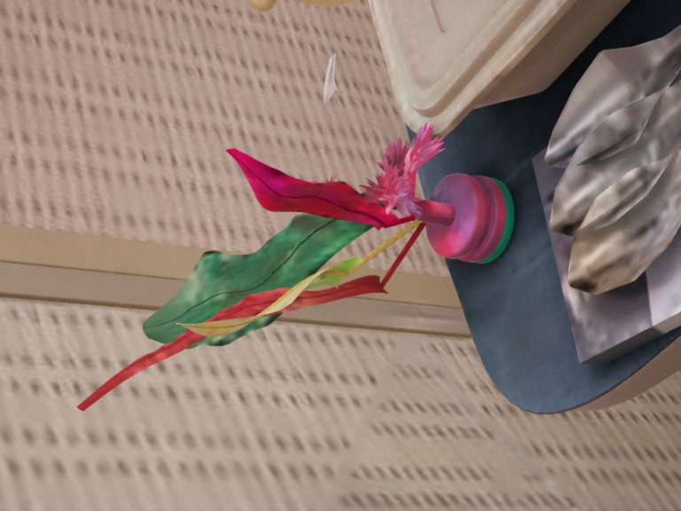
[request] How far apart are the colourful feather shuttlecock seen at column 461, row 218 and the point at column 388, row 348 in real space, point to point, in metres? Just the number.
[reply] 0.349
[request] Where along the depth axis is the colourful feather shuttlecock seen at column 461, row 218, counting from the camera, in metres? Just the number.
[reply] 0.558
[request] Report the point-to-point distance between the point at column 66, row 98 and the point at column 437, row 462. In metres, please. Just the number.
[reply] 0.368
